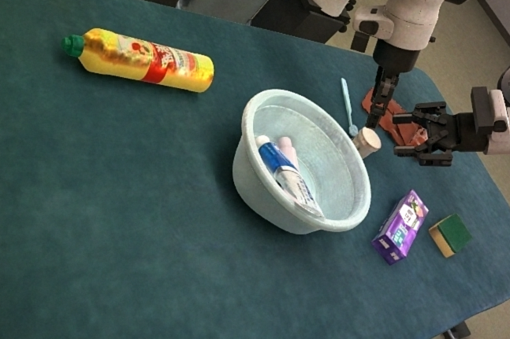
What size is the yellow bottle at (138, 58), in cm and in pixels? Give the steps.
Physical span ≈ 20.2 cm
Edge pixels: (83, 47), (213, 73)
Apparent span = √((213 − 83)² + (73 − 47)²) = 133 px
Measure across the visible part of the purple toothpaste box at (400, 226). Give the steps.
Physical span ≈ 6.5 cm
Edge pixels: (386, 218), (415, 235)
Apparent span = √((415 − 386)² + (235 − 218)²) = 34 px
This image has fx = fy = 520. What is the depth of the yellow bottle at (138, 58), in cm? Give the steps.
Distance from the camera = focal length × physical span / apparent span = 520 × 20.2 / 133 = 79.0 cm
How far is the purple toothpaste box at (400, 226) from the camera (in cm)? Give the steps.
Distance from the camera = focal length × physical span / apparent span = 520 × 6.5 / 34 = 99.4 cm
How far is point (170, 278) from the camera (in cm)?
65.0
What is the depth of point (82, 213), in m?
0.621
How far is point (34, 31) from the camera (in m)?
0.725
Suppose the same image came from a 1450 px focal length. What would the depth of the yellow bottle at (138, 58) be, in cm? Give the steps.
Distance from the camera = focal length × physical span / apparent span = 1450 × 20.2 / 133 = 220.2 cm
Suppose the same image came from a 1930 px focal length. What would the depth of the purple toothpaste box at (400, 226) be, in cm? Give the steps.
Distance from the camera = focal length × physical span / apparent span = 1930 × 6.5 / 34 = 369.0 cm
